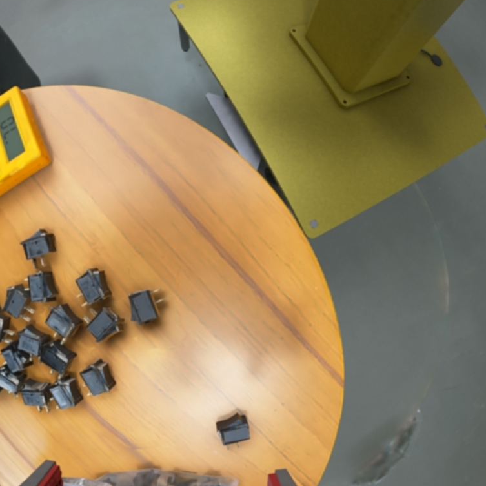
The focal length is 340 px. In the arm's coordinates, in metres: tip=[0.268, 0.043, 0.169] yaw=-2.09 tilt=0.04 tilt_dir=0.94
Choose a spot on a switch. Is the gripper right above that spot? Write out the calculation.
Switch: pixel (233, 430)
Where the gripper would land: (181, 406)
Error right in the picture: about 0.035 m
Error up in the picture: about -0.011 m
Picture right, in the arm's axes = (cos(yaw), sin(yaw)) = (cos(-2.09), sin(-2.09)) = (-0.496, -0.868)
Picture up, in the arm's axes = (-sin(yaw), cos(yaw)) = (0.868, -0.496)
Move = error right * picture right + error up * picture up = 0.035 * (-0.496, -0.868) + (-0.011) * (0.868, -0.496) = (-0.027, -0.025) m
Target = tip + move = (0.268, 0.043) + (-0.027, -0.025) = (0.241, 0.018) m
Length of the move = sqrt((-0.027)^2 + (-0.025)^2) = 0.037 m
Lined up (within 0.02 m)? 0.037 >= 0.02, so no
